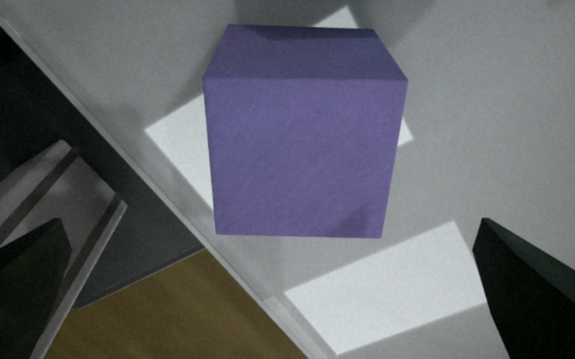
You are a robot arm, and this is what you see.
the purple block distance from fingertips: 4.5 centimeters
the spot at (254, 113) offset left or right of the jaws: 0.6 centimeters left
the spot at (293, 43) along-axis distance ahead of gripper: 7.4 centimeters
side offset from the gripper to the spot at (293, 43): 0.6 centimeters right
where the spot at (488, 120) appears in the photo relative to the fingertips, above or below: above
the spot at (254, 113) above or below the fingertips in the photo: above
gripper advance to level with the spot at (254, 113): 3.9 centimeters
